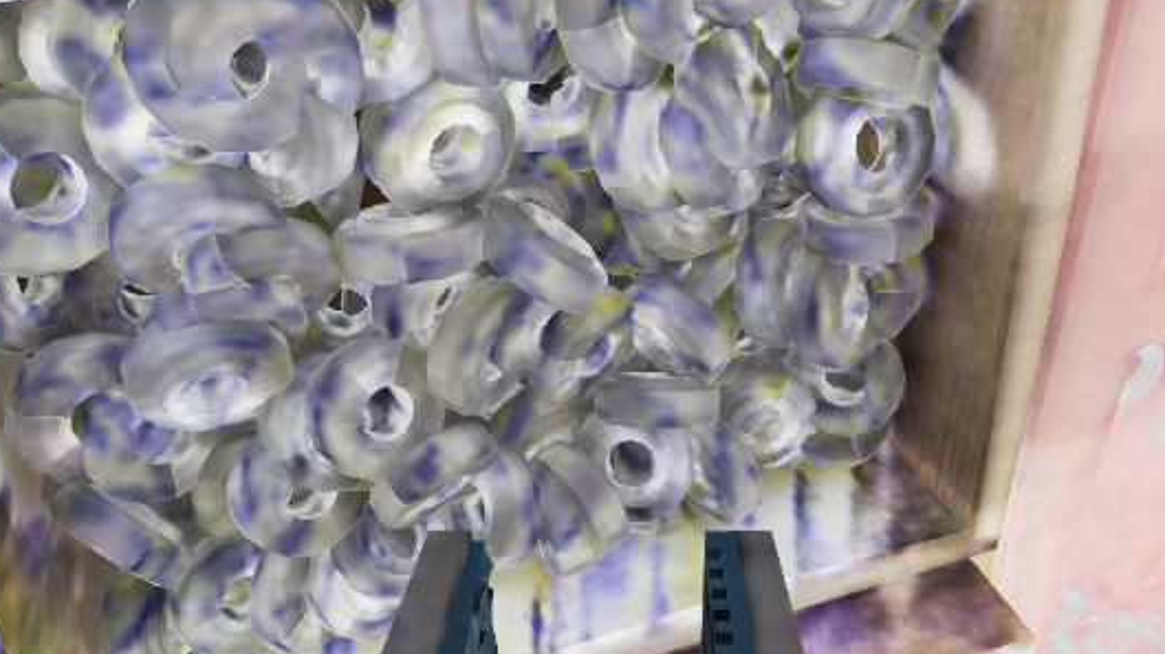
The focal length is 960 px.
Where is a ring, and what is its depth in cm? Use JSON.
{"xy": [71, 212], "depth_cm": 12.1}
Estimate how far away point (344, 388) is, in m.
0.142
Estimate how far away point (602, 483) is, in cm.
16.4
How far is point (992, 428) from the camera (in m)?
0.162
